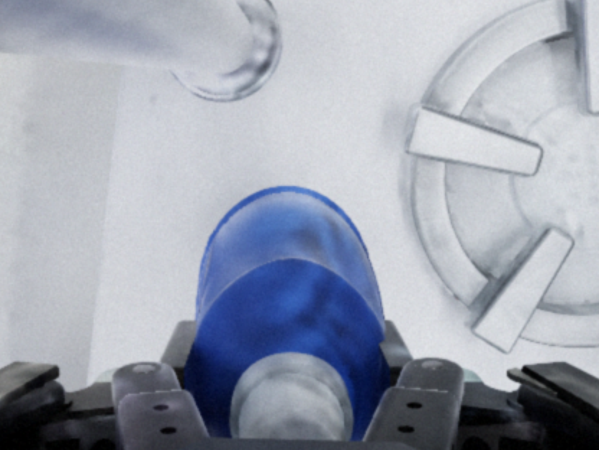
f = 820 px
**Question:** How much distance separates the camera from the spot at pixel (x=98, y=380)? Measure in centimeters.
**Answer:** Approx. 16.4cm

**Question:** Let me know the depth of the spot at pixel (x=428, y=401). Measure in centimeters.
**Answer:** Approx. 12.9cm

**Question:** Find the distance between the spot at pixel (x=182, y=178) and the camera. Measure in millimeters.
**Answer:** Approx. 313mm

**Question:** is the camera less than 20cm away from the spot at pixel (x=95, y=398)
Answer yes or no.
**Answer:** Yes

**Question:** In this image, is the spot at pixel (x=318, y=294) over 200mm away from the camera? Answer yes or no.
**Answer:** No

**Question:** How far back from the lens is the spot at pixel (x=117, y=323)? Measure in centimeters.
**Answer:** Approx. 32.1cm

